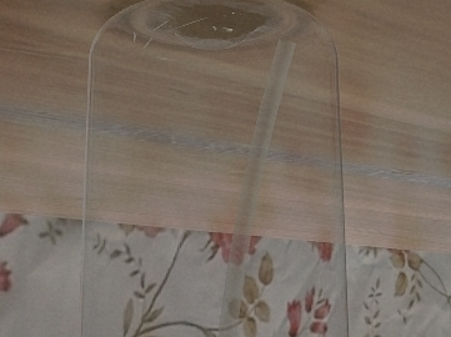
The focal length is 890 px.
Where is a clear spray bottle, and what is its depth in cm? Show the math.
Pixel: (254, 235)
Edges: (85, 164), (342, 164)
Span in pixels = 342 − 85 = 257 px
Real span ≈ 5.6 cm
Depth = focal length × real span / span in pixels = 890 × 5.6 / 257 = 19.4 cm
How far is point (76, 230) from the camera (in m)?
0.626
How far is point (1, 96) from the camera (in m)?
0.293
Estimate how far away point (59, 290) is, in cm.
61.0
